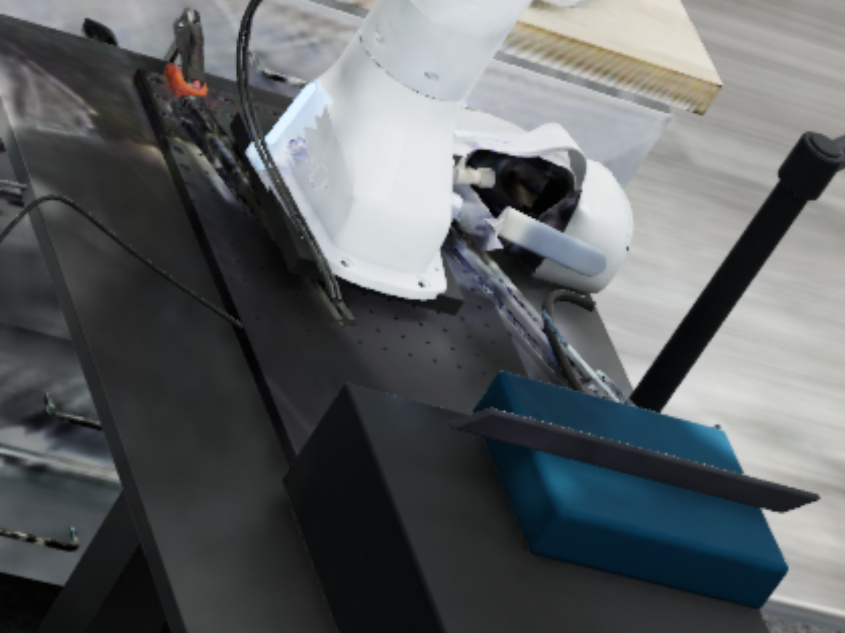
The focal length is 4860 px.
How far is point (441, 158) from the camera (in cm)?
419.6
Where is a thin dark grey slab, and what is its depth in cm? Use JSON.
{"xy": [625, 456], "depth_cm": 389.5}
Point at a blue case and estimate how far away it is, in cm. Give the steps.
Pixel: (704, 538)
Edge pixels: (505, 494), (788, 567)
Size in pixels = √((788 − 505)² + (567 − 494)²) = 292 px
Real size ≈ 24.3 cm
Distance = focal length × real size ÷ size in pixels = 4860 × 24.3 ÷ 292 = 404.4 cm
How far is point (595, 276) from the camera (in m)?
4.416
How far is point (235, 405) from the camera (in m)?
4.004
